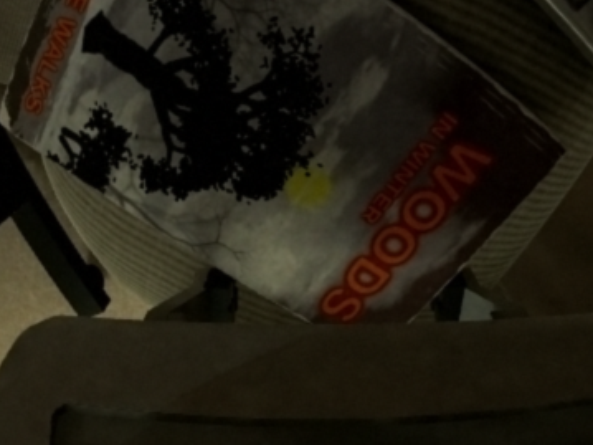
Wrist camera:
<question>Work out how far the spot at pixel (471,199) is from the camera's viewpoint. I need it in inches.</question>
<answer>approximately 5.9 in</answer>
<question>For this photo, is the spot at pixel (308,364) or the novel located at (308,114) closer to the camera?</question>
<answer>the spot at pixel (308,364)</answer>
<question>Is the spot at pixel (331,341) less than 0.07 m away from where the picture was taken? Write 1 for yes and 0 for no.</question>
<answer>0</answer>
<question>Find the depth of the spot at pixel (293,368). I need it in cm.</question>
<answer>approximately 12.1 cm</answer>
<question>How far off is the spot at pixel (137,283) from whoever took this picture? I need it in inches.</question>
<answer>approximately 9.3 in</answer>
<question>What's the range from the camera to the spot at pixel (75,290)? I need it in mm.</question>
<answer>approximately 904 mm</answer>
